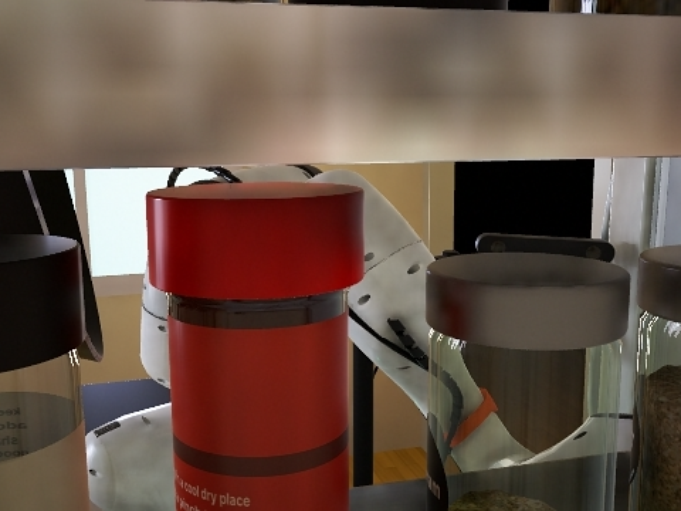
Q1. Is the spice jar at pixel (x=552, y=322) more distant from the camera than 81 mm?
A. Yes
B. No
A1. A.

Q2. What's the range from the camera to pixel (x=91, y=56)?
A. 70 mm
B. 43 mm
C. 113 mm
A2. C.

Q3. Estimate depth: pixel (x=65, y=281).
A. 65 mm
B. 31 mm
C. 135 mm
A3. C.

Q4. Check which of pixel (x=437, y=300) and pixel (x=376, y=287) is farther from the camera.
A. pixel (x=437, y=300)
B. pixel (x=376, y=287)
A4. B.

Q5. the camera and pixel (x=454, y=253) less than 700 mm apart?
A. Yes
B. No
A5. B.

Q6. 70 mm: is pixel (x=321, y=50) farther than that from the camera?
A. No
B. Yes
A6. B.

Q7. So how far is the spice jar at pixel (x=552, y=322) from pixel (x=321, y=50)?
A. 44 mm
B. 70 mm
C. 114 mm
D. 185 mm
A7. B.

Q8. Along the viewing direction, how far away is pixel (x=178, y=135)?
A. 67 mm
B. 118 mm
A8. B.

